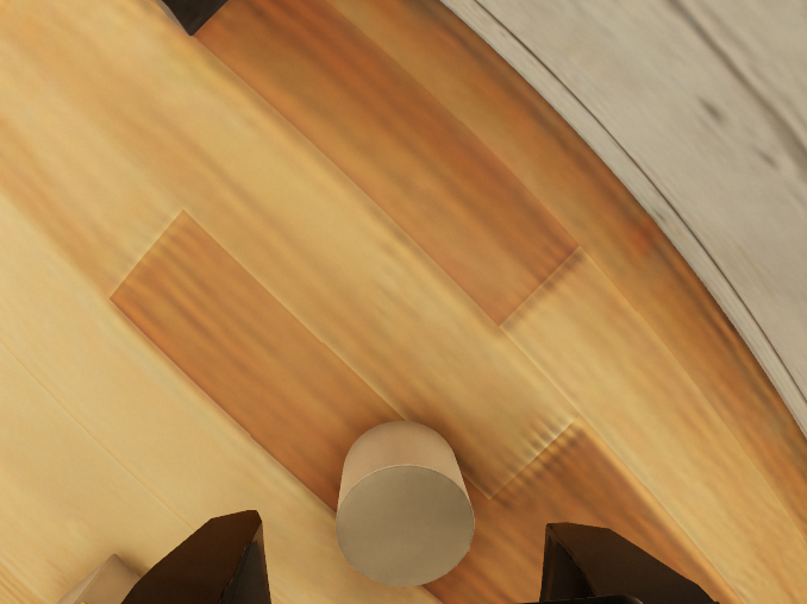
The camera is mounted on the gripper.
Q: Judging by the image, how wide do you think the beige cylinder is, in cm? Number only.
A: 2.7
